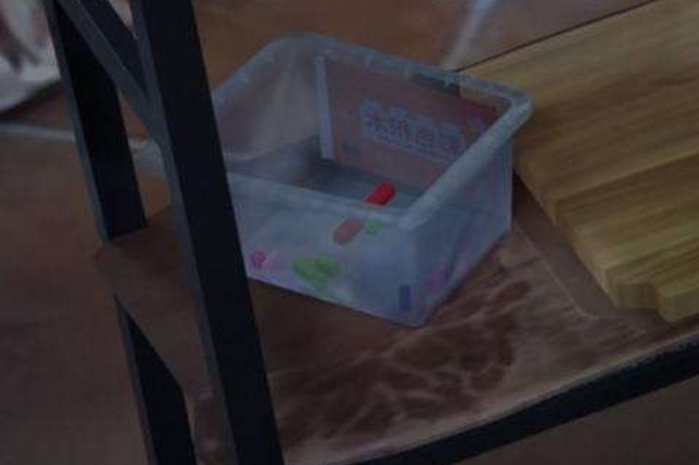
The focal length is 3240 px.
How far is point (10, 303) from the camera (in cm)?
297.5
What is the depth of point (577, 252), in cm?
227.0
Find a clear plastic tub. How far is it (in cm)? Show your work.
Pixel: (451, 158)
Endpoints: (322, 298), (389, 54)
Size in pixels = sqrt((389 - 322)^2 + (298 - 54)^2) = 253 px
Actual size: about 18.0 cm
Distance from the camera = focal length * actual size / size in pixels = 3240 * 18.0 / 253 = 230.5 cm
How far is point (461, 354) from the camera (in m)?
2.198
